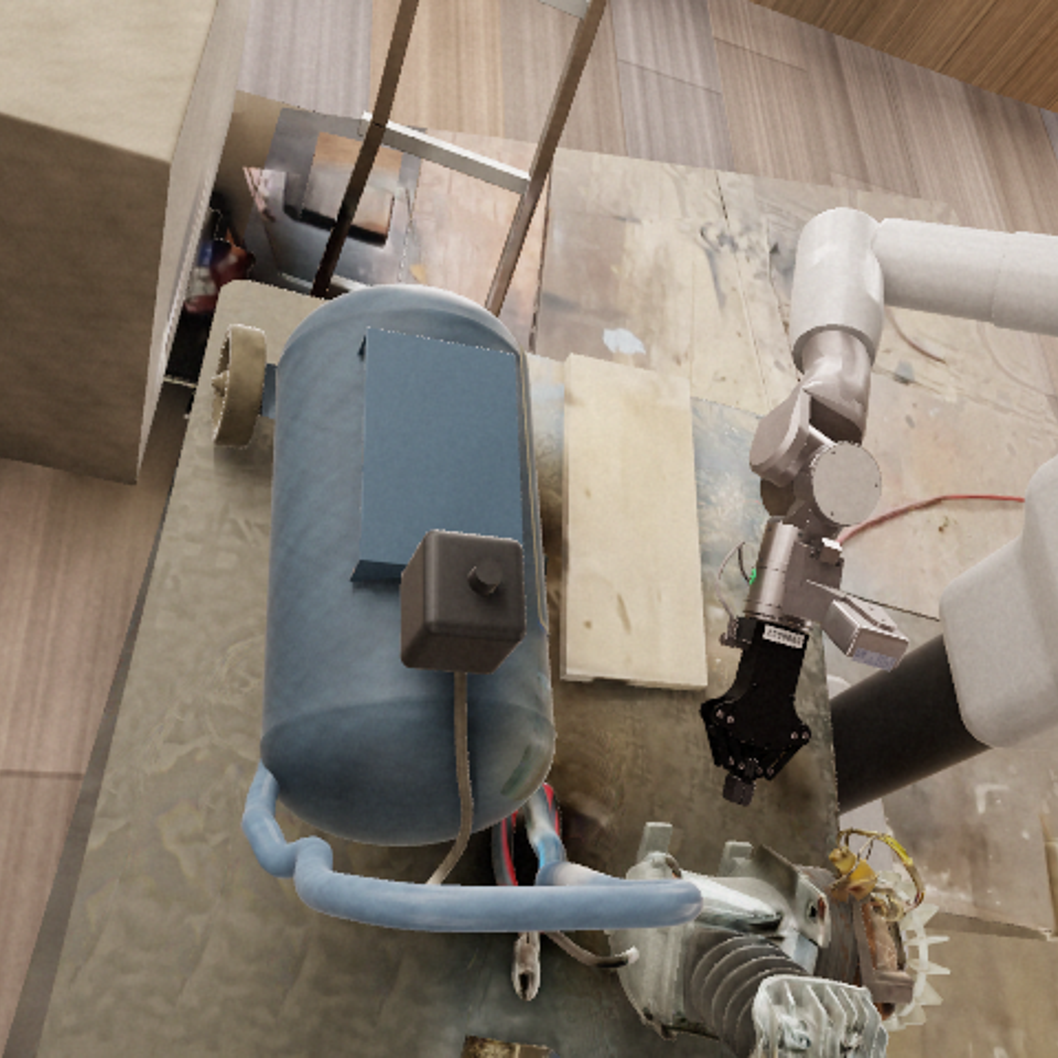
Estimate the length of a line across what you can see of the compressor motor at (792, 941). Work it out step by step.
Physical size: about 28.4 cm
Opposite edges: (608, 937), (929, 945)
Size in the image = sqrt((929 - 608)^2 + (945 - 937)^2) = 321 px
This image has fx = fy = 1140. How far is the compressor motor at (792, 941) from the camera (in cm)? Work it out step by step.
Depth = focal length * physical size / size in the image = 1140 * 28.4 / 321 = 100.9 cm
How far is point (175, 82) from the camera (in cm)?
128.0
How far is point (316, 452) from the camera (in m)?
0.88
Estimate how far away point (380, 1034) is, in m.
0.93
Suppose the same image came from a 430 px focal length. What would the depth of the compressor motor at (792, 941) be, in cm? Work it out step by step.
Depth = focal length * physical size / size in the image = 430 * 28.4 / 321 = 38.0 cm
